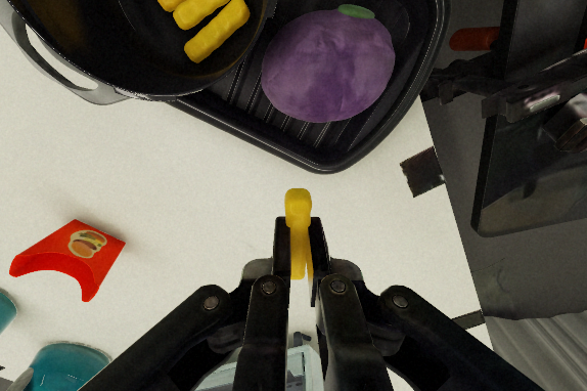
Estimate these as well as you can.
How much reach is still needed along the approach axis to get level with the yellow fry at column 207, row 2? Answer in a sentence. Along the gripper's pointing direction, the yellow fry at column 207, row 2 lies ahead of the fingertips by 10.8 cm.
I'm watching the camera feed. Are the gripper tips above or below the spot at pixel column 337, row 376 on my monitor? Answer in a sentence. In the photo, the gripper tips are above the spot at pixel column 337, row 376.
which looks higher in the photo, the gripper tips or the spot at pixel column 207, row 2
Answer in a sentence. In the photo, the spot at pixel column 207, row 2 appears higher than the gripper tips.
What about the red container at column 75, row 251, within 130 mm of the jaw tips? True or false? false
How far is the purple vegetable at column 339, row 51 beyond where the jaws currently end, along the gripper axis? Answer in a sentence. Ignoring sideways offset, the purple vegetable at column 339, row 51 is ahead of the fingertips along the gripper's axis by 6.4 cm.
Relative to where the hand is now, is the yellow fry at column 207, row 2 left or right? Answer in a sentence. Compared with the jaws, the yellow fry at column 207, row 2 is off to the left.
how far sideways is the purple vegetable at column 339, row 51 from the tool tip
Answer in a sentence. Taken left-right from the claw, the purple vegetable at column 339, row 51 is located 2.5 cm to the right.
